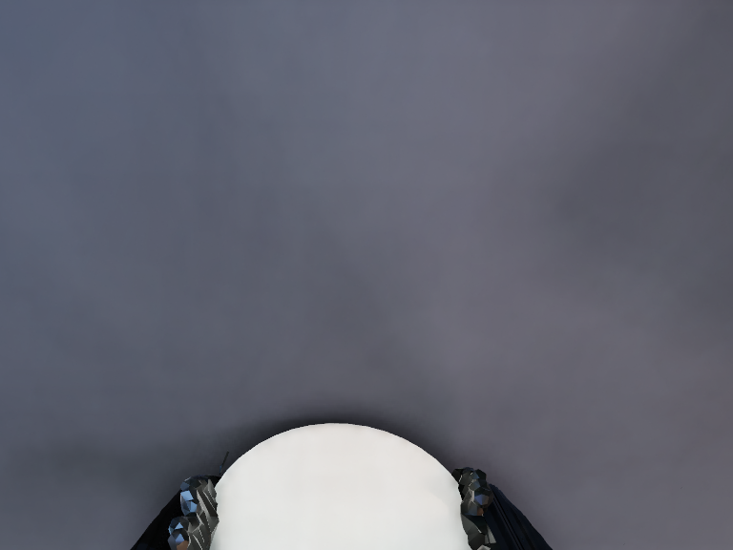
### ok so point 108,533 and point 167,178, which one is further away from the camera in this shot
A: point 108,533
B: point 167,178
A

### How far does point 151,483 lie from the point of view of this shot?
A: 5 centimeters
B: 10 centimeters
B

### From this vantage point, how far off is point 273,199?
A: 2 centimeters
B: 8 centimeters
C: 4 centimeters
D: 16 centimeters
B

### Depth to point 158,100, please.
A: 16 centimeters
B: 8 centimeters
B

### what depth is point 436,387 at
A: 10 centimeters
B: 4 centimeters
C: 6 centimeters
A

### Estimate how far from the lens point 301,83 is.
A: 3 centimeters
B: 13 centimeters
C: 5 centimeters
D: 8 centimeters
D

